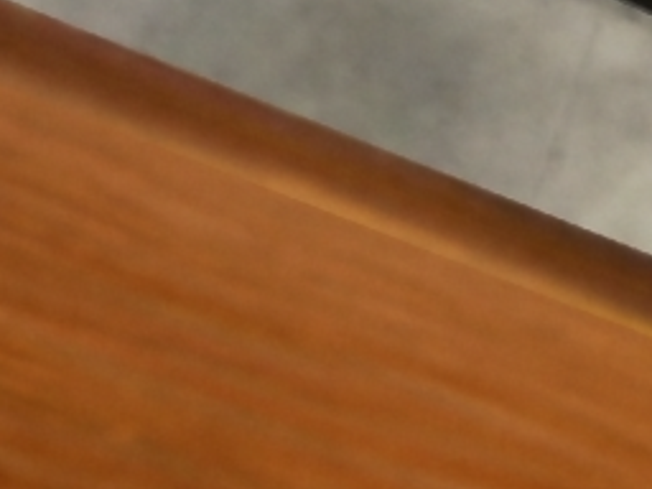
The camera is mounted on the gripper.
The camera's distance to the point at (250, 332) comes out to 0.175 m.
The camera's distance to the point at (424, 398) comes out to 0.179 m.
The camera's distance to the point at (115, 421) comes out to 0.174 m.
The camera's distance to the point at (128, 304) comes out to 0.173 m.
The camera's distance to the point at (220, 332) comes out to 0.175 m.
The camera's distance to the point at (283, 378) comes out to 0.176 m.
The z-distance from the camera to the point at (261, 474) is 0.178 m.
